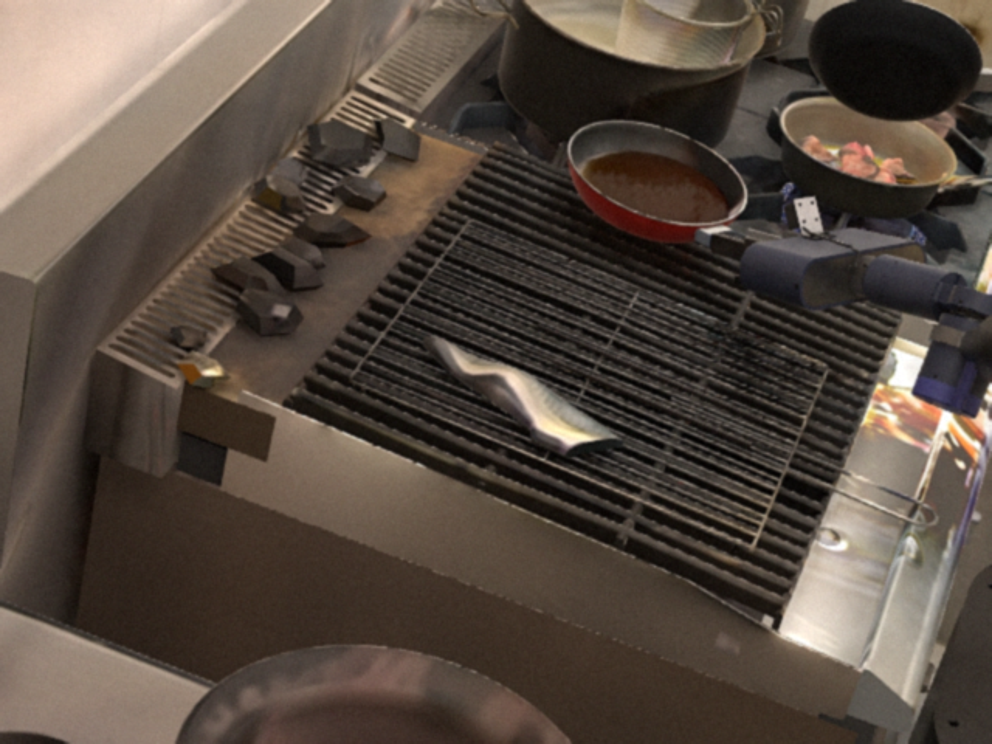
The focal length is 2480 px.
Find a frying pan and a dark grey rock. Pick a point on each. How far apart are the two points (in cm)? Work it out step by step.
Frying pan: at (878, 39), depth: about 251.8 cm
Dark grey rock: at (394, 137), depth: about 256.2 cm
Difference across the image: about 50.2 cm
Depth difference = 256.2 - 251.8 = 4.4 cm
Distance = sqrt(difference across the image^2 + depth difference^2) = sqrt(50.2^2 + 4.4^2) = 50.4 cm
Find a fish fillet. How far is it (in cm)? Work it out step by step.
Pixel: (496, 378)
Edge pixels: (429, 336), (594, 451)
Size in the image = sqrt((594 - 429)^2 + (451 - 336)^2) = 201 px
True size: about 18.7 cm
Depth = focal length * true size / size in the image = 2480 * 18.7 / 201 = 230.7 cm
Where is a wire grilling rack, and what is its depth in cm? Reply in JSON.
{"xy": [699, 413], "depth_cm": 226.2}
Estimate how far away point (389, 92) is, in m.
2.660
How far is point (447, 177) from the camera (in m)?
2.546
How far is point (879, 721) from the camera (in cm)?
208.0
